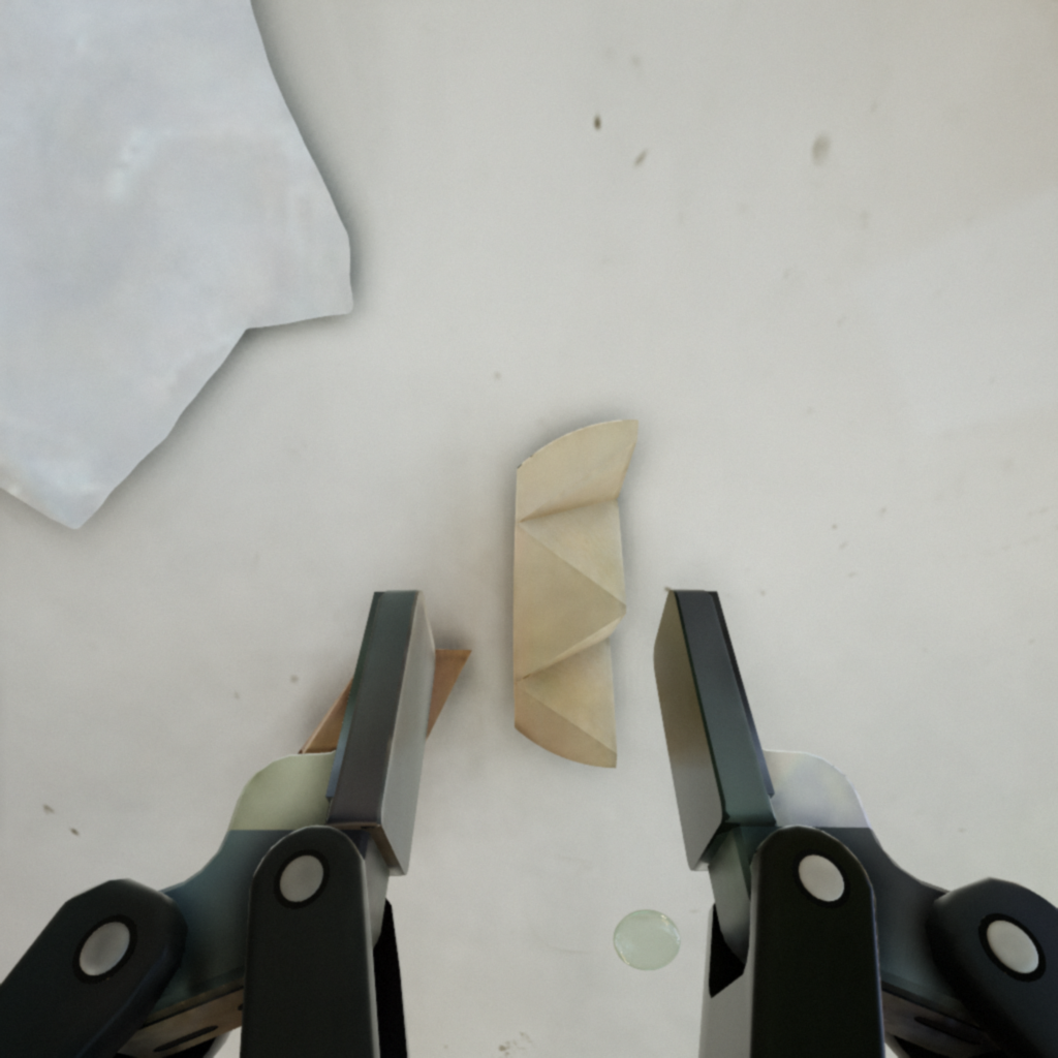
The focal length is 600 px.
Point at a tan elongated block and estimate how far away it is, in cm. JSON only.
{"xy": [558, 538], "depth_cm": 12.0}
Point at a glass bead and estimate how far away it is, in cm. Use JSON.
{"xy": [644, 948], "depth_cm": 16.5}
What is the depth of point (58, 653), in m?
0.153
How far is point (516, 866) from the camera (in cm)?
16.9
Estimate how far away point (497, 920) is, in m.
0.174
